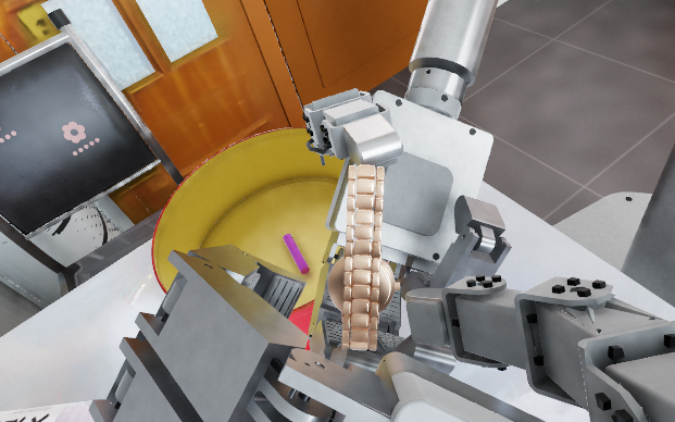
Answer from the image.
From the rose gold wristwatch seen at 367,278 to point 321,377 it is 11.3 centimetres.
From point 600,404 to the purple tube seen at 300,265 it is 43.8 centimetres.
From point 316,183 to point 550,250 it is 30.7 centimetres.
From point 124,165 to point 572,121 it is 147.0 centimetres.
